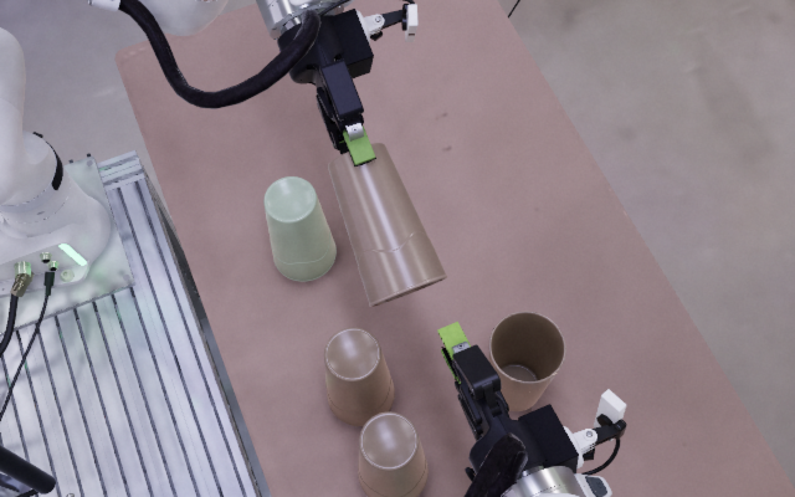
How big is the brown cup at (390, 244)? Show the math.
Real size ~ 14.5 cm
Edges: (361, 165), (409, 294)
Size in the image = sqrt((409 - 361)**2 + (294 - 165)**2) = 138 px
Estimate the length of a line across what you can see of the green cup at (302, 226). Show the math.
Real size ~ 8.0 cm
Edges: (269, 238), (325, 219)
Size in the image = sqrt((325 - 269)**2 + (238 - 219)**2) = 59 px
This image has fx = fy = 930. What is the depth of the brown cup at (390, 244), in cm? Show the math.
Distance from the camera = focal length * real size / size in the image = 930 * 14.5 / 138 = 97.7 cm
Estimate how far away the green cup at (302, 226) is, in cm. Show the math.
Distance from the camera = focal length * real size / size in the image = 930 * 8.0 / 59 = 126.1 cm
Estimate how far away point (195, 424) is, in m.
1.352
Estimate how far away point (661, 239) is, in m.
2.291
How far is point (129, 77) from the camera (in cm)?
145.2
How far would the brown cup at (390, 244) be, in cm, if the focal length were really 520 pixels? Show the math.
Distance from the camera = focal length * real size / size in the image = 520 * 14.5 / 138 = 54.6 cm
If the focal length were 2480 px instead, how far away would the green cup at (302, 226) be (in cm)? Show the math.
Distance from the camera = focal length * real size / size in the image = 2480 * 8.0 / 59 = 336.3 cm
